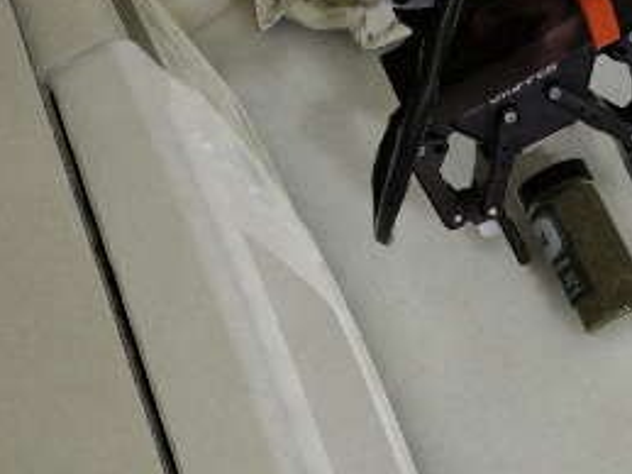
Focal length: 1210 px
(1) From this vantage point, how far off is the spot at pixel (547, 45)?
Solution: 50.7 centimeters
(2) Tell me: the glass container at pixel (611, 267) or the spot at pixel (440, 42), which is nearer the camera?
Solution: the spot at pixel (440, 42)
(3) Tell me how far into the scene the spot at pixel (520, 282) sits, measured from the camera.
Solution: 70.2 centimeters
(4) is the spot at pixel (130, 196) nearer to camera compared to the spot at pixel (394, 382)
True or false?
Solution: true
